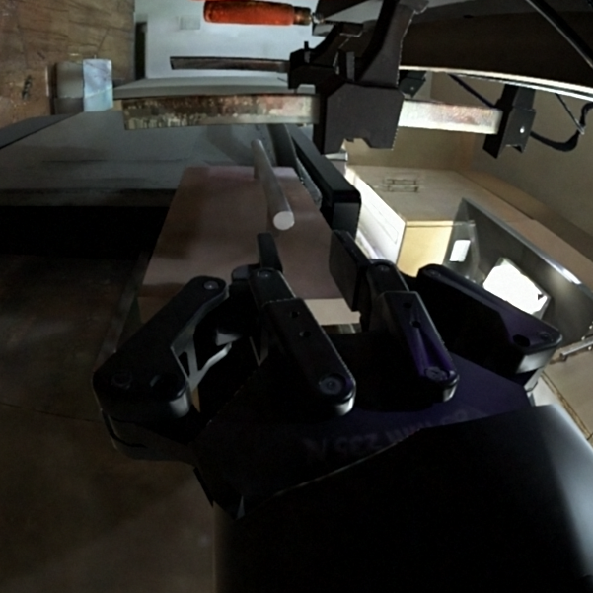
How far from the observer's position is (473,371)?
0.295 ft

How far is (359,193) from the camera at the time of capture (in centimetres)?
44.0

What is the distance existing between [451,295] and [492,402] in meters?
0.049

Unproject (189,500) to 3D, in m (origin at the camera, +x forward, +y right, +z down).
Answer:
(0.204, -0.061, 0.135)

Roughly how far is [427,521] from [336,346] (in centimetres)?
6.6

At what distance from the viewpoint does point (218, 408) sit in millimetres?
282

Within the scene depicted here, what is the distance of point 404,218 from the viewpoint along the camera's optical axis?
54.43 inches

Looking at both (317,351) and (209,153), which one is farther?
(209,153)

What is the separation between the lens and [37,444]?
20.4cm

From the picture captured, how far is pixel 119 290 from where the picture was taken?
37.5 cm

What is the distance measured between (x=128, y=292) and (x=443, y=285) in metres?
0.296

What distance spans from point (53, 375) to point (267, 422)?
275 millimetres

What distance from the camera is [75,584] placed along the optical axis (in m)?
0.137

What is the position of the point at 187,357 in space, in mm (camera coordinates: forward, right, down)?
(102, -31, 19)

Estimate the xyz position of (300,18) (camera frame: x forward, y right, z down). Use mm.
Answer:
(215, 10, -206)

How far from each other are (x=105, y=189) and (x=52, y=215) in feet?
0.283

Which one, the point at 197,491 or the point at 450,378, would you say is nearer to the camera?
the point at 450,378

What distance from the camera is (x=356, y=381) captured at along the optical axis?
8.8 cm

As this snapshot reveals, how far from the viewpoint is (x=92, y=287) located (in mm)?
370

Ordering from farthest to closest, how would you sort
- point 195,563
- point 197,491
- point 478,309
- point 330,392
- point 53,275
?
point 53,275, point 197,491, point 195,563, point 478,309, point 330,392

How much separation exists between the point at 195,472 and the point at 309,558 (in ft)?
0.164

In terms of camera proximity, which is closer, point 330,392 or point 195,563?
point 330,392

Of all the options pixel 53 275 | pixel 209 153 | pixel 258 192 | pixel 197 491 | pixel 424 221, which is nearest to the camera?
pixel 197 491
